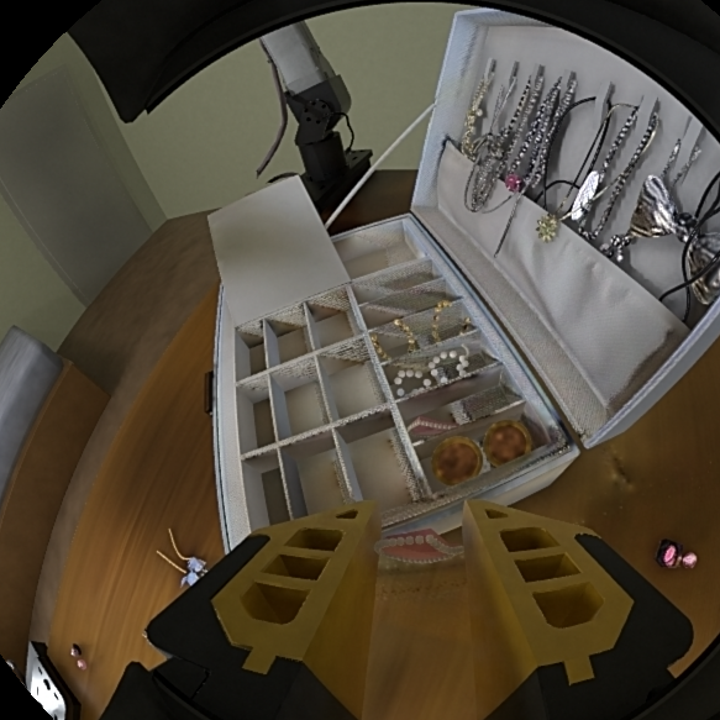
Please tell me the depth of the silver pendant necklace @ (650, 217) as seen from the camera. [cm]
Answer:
8.1 cm
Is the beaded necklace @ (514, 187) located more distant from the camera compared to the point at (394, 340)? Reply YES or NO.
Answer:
NO
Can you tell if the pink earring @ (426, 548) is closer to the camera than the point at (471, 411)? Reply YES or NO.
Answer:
YES
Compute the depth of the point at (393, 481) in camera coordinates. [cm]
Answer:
15.8 cm
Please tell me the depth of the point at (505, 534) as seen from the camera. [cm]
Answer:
6.2 cm
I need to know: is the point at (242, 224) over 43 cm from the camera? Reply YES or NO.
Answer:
NO
